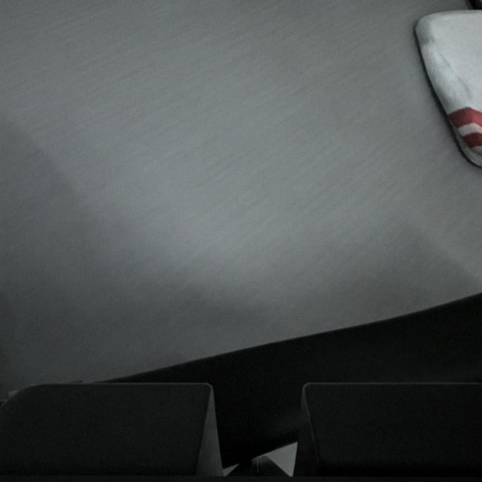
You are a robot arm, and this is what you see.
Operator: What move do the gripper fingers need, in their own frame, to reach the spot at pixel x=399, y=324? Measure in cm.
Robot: right 3.8 cm, up 4.1 cm, forward 1.3 cm
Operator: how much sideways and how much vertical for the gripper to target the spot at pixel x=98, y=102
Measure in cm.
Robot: left 7.9 cm, up 6.3 cm
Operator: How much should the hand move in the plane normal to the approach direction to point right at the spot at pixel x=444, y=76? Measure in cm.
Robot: right 11.0 cm, up 6.5 cm
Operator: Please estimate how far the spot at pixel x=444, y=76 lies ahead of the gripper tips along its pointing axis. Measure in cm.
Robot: approx. 22.3 cm
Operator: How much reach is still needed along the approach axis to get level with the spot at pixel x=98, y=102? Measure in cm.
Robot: approx. 16.8 cm
